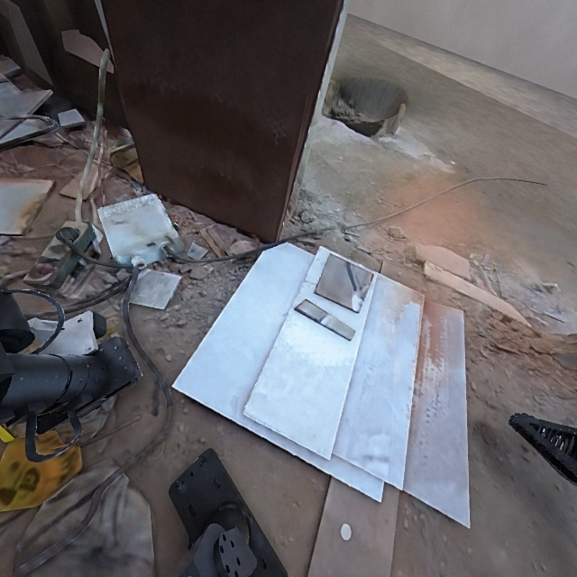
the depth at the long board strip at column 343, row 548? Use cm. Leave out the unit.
26.9
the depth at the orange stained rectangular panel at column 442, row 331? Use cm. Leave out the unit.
43.5
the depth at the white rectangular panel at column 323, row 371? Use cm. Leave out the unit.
34.6
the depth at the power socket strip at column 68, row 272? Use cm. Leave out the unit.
37.1
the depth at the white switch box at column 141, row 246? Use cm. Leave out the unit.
38.8
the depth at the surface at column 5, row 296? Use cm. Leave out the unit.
17.8
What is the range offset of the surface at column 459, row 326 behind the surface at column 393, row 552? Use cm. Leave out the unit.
15.9
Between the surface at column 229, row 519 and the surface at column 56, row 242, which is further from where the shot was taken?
surface at column 56, row 242
